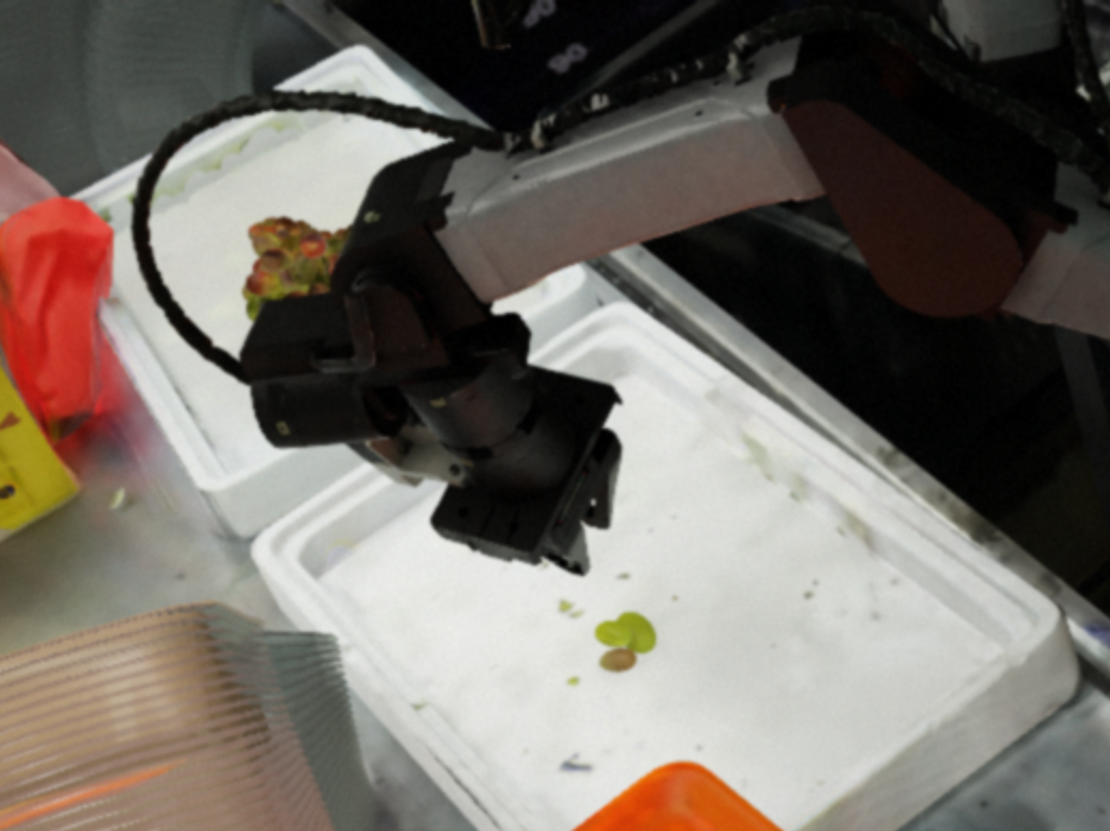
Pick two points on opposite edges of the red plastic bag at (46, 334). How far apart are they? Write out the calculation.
Real size ≈ 17.2 cm
Endpoints: (46, 199), (46, 434)
Size in pixels = 434 − 199 = 235 px
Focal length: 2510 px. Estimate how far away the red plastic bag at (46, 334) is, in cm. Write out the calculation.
Depth = focal length × real size / size in pixels = 2510 × 17.2 / 235 = 183.7 cm
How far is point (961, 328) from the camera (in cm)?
173.8
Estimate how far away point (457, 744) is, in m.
1.398
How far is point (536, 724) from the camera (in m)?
1.432
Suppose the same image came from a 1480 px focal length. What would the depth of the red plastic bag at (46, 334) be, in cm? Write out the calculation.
Depth = focal length × real size / size in pixels = 1480 × 17.2 / 235 = 108.3 cm
